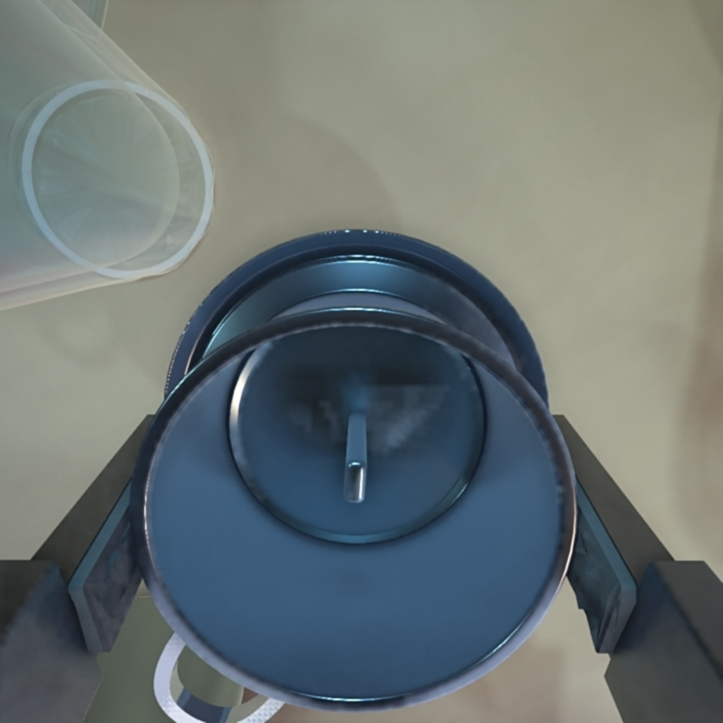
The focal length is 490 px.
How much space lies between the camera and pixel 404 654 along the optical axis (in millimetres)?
93

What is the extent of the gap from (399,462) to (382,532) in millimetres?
20

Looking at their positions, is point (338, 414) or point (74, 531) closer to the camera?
point (74, 531)

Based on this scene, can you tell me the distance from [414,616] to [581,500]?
0.044m

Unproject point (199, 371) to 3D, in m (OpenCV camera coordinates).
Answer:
(-0.024, 0.001, 0.072)

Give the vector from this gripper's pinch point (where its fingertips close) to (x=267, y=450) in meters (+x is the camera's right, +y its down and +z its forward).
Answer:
(-0.022, 0.004, 0.020)

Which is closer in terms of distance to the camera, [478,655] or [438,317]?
[478,655]

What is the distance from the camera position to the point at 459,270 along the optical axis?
11.5 cm

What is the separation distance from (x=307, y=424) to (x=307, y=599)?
0.039 m

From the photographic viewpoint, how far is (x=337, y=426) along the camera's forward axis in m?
0.121

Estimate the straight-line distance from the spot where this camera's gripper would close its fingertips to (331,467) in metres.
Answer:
0.023

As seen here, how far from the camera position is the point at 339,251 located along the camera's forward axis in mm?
115

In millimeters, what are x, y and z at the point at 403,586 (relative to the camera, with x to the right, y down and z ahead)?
(9, 50, 111)

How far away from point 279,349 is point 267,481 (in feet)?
0.112

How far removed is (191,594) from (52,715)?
0.085 feet

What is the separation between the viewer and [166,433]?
75 millimetres

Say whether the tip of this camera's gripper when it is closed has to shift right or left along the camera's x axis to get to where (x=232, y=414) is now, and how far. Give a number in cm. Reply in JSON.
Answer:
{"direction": "left", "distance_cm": 3.0}

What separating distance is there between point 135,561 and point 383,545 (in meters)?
0.065

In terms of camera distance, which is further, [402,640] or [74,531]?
[402,640]

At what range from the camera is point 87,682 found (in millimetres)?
70

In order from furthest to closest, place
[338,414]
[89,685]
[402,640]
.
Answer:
[338,414] > [402,640] > [89,685]

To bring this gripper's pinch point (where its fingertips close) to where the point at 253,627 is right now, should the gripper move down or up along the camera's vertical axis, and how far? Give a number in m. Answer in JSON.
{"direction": "down", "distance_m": 0.032}

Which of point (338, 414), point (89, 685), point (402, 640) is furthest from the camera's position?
point (338, 414)

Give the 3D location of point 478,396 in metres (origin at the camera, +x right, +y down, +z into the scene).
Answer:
(0.028, 0.008, 0.119)

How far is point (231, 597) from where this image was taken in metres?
0.095

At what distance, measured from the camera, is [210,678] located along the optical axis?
0.165m

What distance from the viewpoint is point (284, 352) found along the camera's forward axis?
0.384ft
